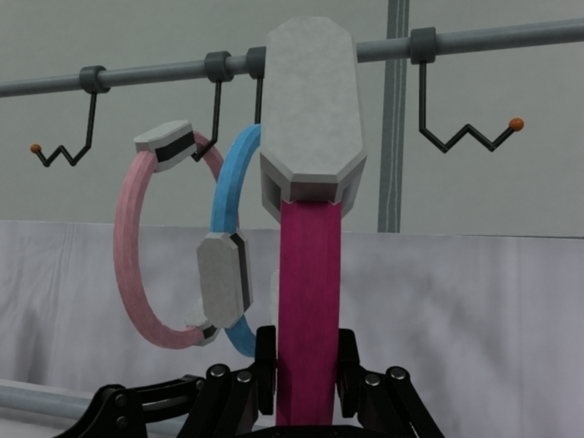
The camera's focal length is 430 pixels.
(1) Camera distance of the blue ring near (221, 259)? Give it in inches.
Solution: 15.4 inches
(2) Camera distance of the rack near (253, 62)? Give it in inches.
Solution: 21.8 inches
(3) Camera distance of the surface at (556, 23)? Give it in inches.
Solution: 18.2 inches
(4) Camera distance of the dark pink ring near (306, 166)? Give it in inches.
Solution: 5.7 inches
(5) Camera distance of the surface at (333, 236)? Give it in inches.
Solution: 6.0 inches
